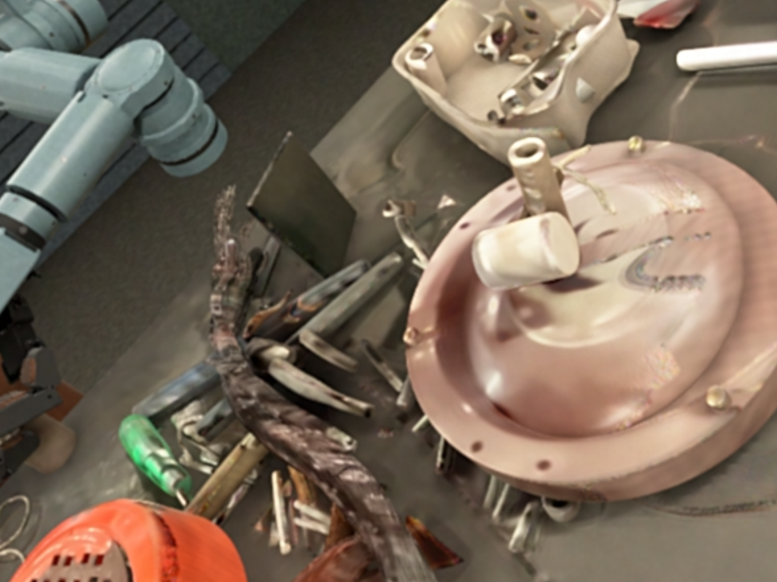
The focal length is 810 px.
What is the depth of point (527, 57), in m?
0.623
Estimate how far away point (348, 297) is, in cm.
53.1
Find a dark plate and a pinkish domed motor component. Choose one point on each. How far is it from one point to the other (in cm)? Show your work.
Dark plate: pixel (305, 213), depth ≈ 56.1 cm
Pinkish domed motor component: pixel (623, 294), depth ≈ 36.2 cm
Offset across the image ≈ 17.7 cm
Depth offset = 56.1 − 36.2 = 19.9 cm
Total distance = √(offset across the image² + depth offset²) = √(17.7² + 19.9²) = 26.6 cm
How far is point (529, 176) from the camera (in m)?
0.346
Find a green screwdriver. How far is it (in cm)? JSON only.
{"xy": [136, 441], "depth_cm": 52.6}
